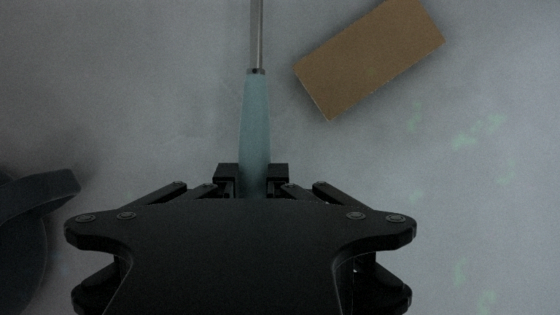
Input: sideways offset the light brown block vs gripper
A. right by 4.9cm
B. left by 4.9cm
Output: A. right by 4.9cm
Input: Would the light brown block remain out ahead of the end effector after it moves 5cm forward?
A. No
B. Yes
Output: A. No
